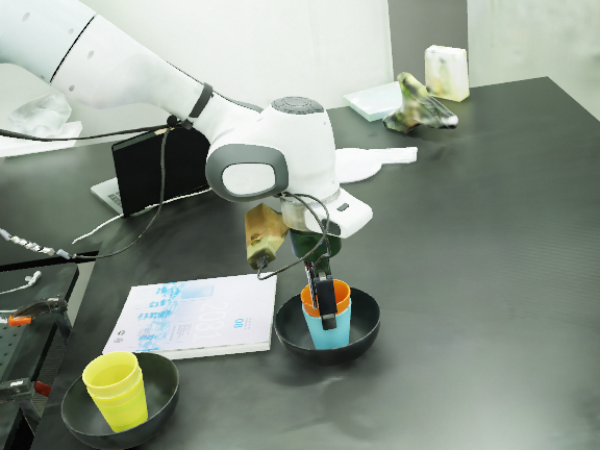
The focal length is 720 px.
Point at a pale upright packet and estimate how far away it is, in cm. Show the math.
Pixel: (453, 73)
Edges: (446, 47), (446, 98)
Span in the image = 98 - 47 = 51 px
Physical span ~ 14.3 cm
Depth = focal length * physical span / span in the image = 720 * 14.3 / 51 = 201.9 cm
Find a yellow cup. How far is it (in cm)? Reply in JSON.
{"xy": [106, 371], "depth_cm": 106.2}
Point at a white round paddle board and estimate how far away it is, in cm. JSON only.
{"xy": [348, 160], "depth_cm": 176.5}
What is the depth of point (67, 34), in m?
0.861
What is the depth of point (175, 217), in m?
1.630
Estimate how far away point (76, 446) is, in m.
1.050
